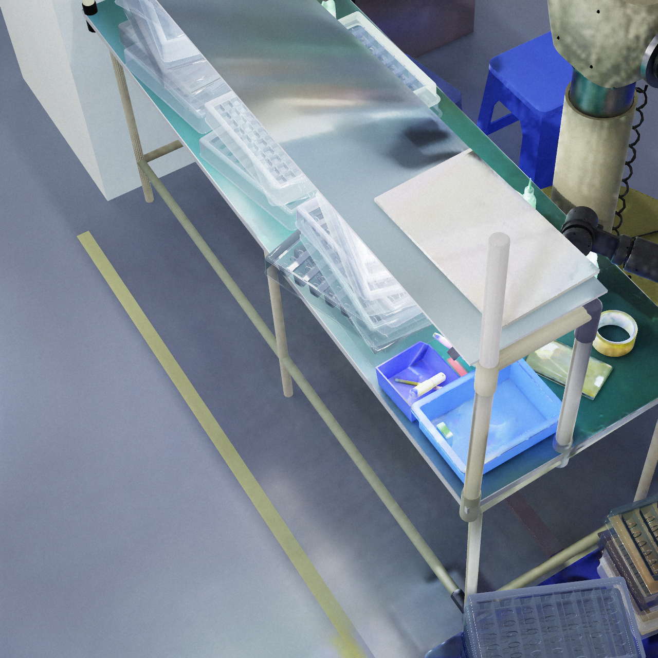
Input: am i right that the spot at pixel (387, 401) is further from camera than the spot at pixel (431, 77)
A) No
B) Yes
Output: A
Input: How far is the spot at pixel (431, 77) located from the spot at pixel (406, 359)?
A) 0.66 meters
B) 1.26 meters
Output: B
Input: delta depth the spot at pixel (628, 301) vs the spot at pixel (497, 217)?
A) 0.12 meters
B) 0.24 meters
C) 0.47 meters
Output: C
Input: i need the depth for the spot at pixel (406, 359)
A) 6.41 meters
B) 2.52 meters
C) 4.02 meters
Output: B
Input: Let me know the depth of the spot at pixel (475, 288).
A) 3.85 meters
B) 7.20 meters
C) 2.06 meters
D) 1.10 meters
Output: C
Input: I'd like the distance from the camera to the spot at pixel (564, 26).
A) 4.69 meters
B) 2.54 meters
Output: B
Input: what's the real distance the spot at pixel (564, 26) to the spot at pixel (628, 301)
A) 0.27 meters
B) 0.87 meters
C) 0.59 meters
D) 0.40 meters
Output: C
